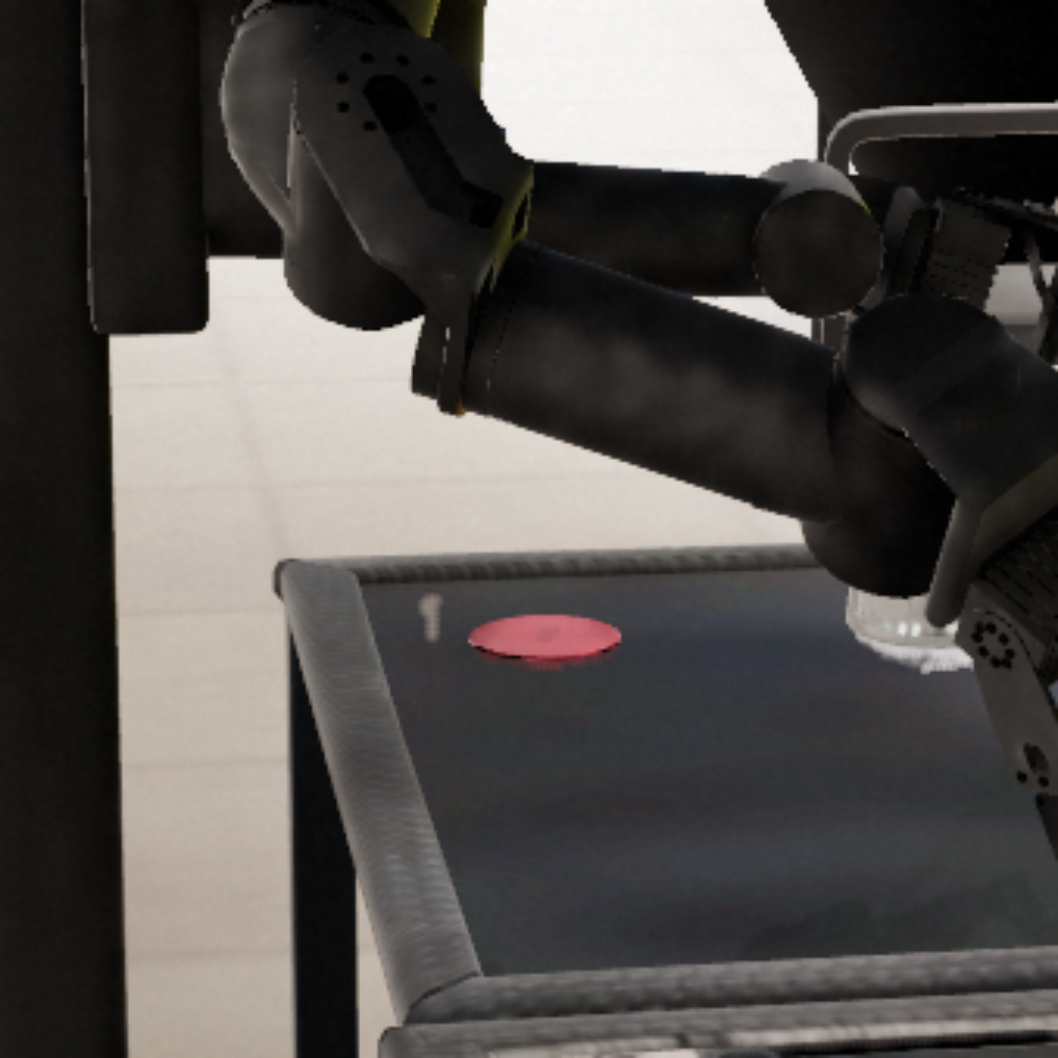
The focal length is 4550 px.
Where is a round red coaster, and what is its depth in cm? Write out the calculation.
Location: (563, 644)
Edge pixels: (472, 638), (621, 638)
Apparent size = 621 - 472 = 149 px
Actual size ≈ 9.1 cm
Distance from the camera = focal length × actual size / apparent size = 4550 × 9.1 / 149 = 277.9 cm
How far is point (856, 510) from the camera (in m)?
1.884
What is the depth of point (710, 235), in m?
2.681
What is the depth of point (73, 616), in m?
2.363
